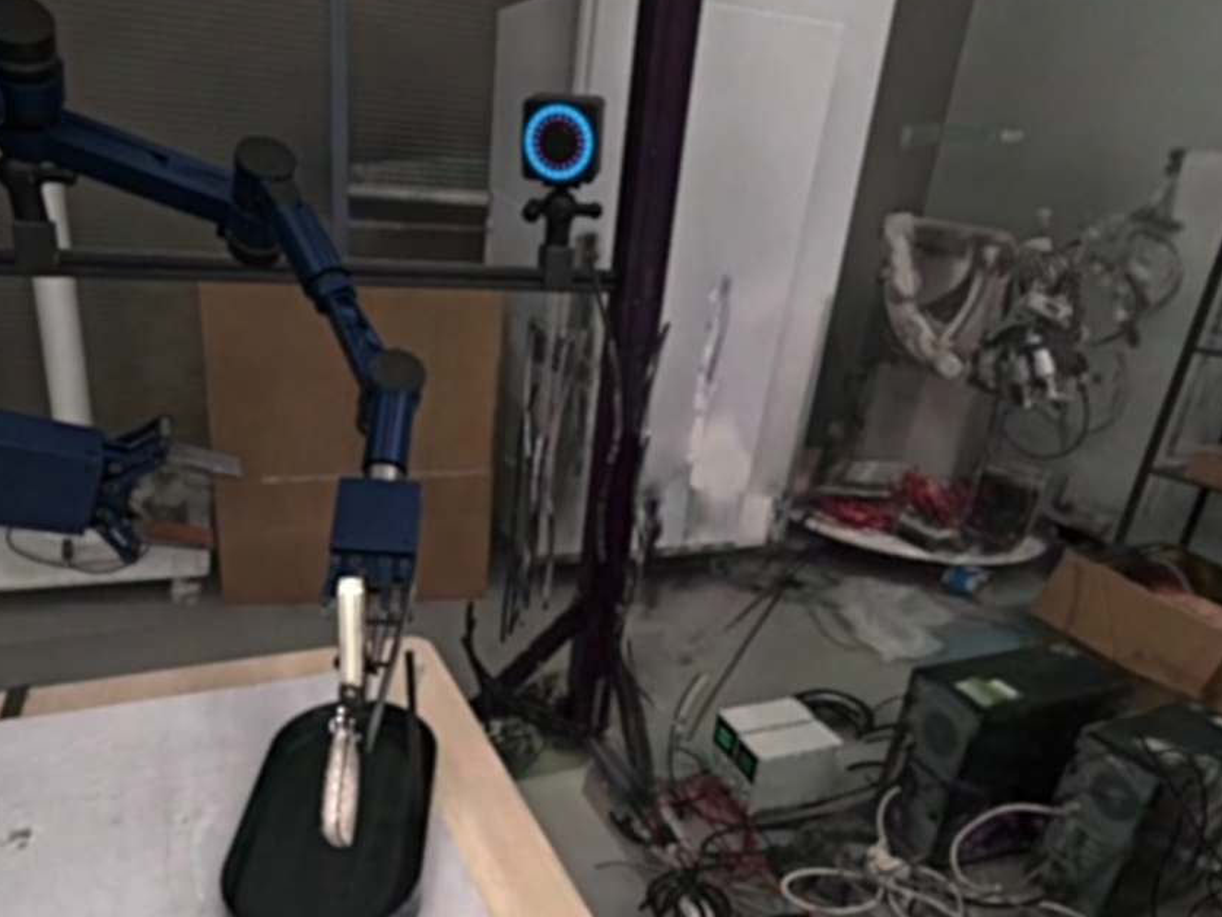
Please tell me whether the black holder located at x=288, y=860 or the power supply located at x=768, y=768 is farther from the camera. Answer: The power supply
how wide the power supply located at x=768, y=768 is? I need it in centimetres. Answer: About 22.2 cm
